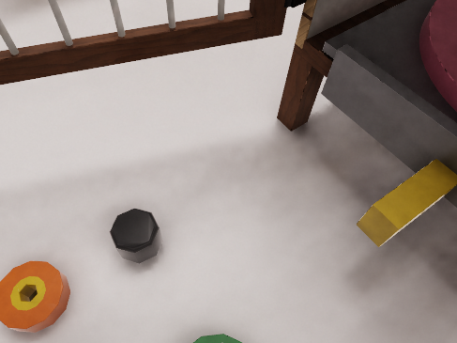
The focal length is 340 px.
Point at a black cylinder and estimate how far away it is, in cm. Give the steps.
Location: (133, 234)
Opposite edges: (124, 211), (148, 259)
Size in pixels = √((148 − 124)² + (259 − 211)²) = 54 px
Physical size ≈ 2.6 cm
Depth = focal length × physical size ÷ size in pixels = 340 × 2.6 ÷ 54 = 16.4 cm
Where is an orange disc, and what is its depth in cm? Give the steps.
Location: (27, 319)
Opposite edges: (8, 273), (55, 321)
Size in pixels = √((55 − 8)² + (321 − 273)²) = 67 px
Physical size ≈ 3.2 cm
Depth = focal length × physical size ÷ size in pixels = 340 × 3.2 ÷ 67 = 16.2 cm
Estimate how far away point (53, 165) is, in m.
0.204
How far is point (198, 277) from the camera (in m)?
0.169
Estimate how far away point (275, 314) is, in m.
0.160
